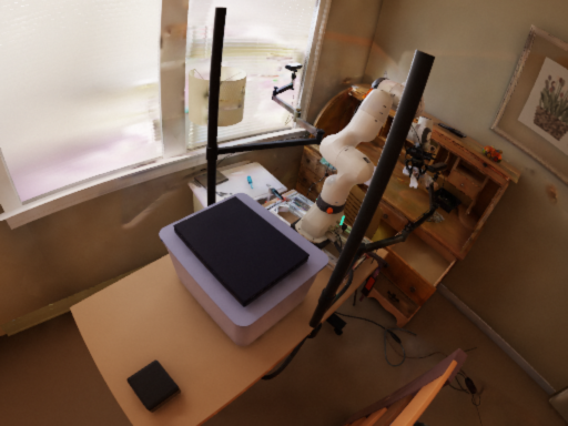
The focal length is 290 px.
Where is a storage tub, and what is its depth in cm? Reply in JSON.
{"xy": [196, 281], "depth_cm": 77.2}
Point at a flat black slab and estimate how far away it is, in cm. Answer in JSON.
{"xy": [234, 252], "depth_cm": 83.0}
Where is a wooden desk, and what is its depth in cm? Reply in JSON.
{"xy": [488, 168], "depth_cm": 131.8}
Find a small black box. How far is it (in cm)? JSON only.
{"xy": [152, 397], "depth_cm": 62.9}
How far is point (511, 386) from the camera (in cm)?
141.8
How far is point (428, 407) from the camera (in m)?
1.347
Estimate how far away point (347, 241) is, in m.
0.675
